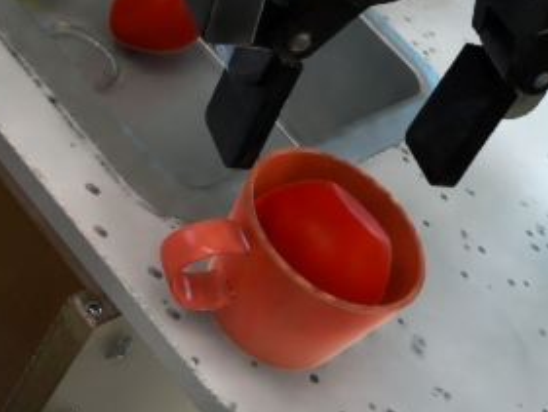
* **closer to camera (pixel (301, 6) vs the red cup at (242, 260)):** pixel (301, 6)
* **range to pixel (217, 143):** 271 millimetres
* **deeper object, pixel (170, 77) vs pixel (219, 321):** pixel (170, 77)
